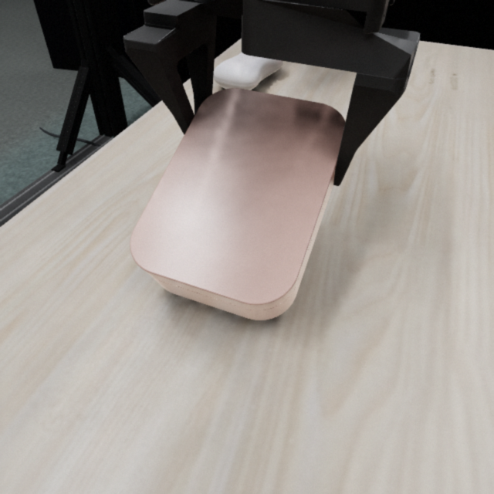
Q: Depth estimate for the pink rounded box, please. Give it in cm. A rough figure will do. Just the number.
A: 22
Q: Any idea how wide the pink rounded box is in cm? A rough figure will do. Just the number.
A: 9
